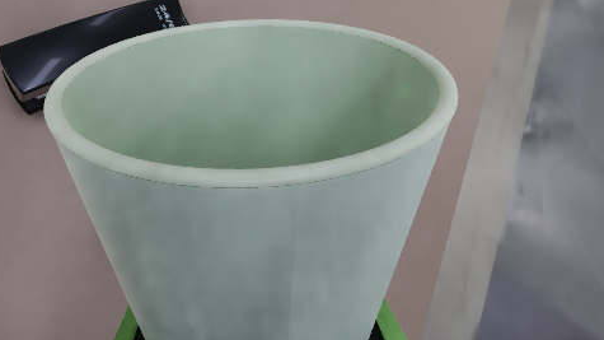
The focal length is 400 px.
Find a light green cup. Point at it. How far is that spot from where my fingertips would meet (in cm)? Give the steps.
Where the fingertips would meet: pixel (255, 298), depth ≈ 16.1 cm
Light green cup: pixel (298, 215), depth ≈ 6.1 cm
Ahead = object depth - fingertip depth = 6.1 - 16.1 = -10.0 cm
Right of the fingertips ≈ 0.5 cm
Down from the fingertips ≈ -4.2 cm
Distance = √(ahead² + right² + down²) = √((-10.0)² + 0.5² + (-4.2)²) = 10.9 cm
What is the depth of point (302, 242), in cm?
6.6
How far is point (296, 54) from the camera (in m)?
0.127
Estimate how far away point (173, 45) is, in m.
0.122
